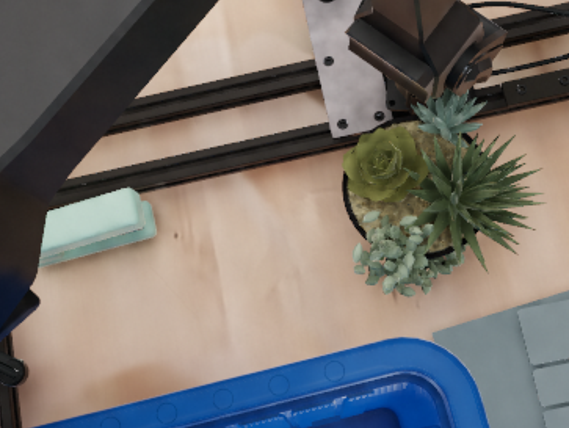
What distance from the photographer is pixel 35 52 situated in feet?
0.807

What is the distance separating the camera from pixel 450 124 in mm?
627

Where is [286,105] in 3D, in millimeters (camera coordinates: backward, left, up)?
(-738, -1, 90)

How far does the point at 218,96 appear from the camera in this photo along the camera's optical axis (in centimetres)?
72.5

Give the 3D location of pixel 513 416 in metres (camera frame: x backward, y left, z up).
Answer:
(-0.658, -0.169, -0.149)

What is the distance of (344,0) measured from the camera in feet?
2.386

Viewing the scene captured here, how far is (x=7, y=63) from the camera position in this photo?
246 millimetres

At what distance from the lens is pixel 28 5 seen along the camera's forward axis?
0.819 feet

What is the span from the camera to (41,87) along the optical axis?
0.244 meters

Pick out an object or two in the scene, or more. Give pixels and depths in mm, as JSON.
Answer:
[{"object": "succulent plant", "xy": [417, 159], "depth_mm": 632}]

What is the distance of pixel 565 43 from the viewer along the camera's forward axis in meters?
0.725
